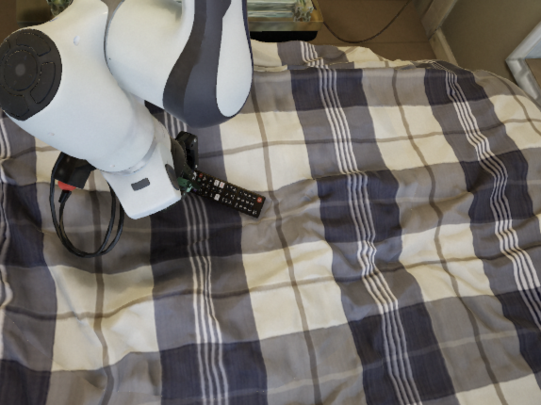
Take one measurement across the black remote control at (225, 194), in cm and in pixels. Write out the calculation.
True size ~ 4.2 cm
Opposite edges: (222, 204), (230, 182)
Size in pixels = sqrt((230 - 222)**2 + (204 - 182)**2) = 23 px
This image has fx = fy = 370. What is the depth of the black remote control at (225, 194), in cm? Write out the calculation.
Distance = focal length * true size / size in pixels = 370 * 4.2 / 23 = 67.6 cm
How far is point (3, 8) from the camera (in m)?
1.57
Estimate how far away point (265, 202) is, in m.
0.70
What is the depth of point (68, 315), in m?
0.54
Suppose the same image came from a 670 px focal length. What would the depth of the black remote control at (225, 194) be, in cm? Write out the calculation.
Distance = focal length * true size / size in pixels = 670 * 4.2 / 23 = 122.3 cm
